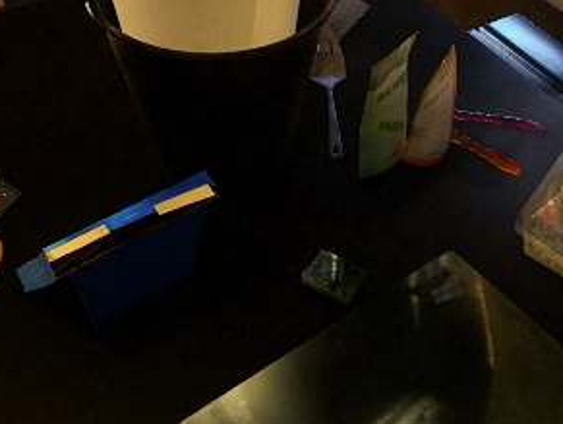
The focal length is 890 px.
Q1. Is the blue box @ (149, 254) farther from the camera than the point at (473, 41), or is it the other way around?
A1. point at (473, 41)

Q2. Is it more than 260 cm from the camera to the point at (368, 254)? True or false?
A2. False.

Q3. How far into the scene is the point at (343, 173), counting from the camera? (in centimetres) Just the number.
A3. 118.6

